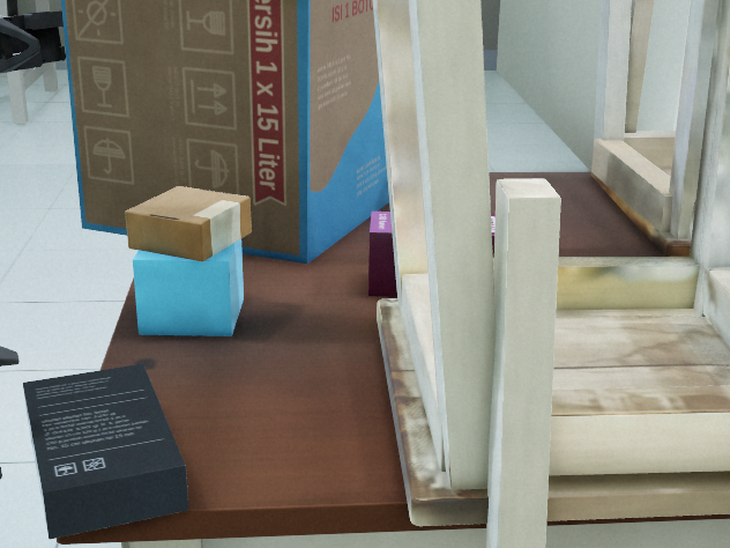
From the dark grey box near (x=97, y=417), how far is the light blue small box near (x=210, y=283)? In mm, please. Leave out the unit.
218
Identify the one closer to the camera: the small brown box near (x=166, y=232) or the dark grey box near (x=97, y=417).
dark grey box
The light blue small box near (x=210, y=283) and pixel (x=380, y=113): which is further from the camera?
pixel (x=380, y=113)
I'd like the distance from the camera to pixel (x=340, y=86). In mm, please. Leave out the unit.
1121
